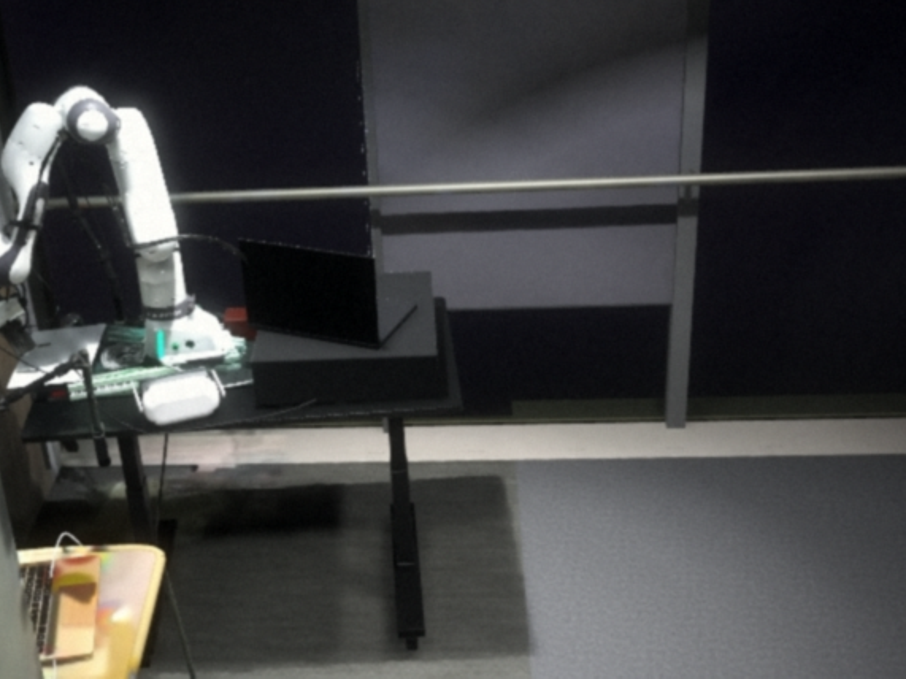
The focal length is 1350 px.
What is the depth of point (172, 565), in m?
3.964
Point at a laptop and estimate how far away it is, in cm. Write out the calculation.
Pixel: (349, 300)
Opposite edges: (242, 281), (415, 310)
Apparent span = sqrt((415 - 242)^2 + (310 - 281)^2) = 175 px
Physical span ≈ 43.4 cm
Distance = focal length * physical span / apparent span = 1350 * 43.4 / 175 = 334.8 cm
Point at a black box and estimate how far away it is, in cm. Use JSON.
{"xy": [281, 373], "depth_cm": 319.5}
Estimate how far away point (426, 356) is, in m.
3.161
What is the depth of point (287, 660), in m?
3.562
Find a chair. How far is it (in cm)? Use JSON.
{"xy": [118, 646], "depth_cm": 252.2}
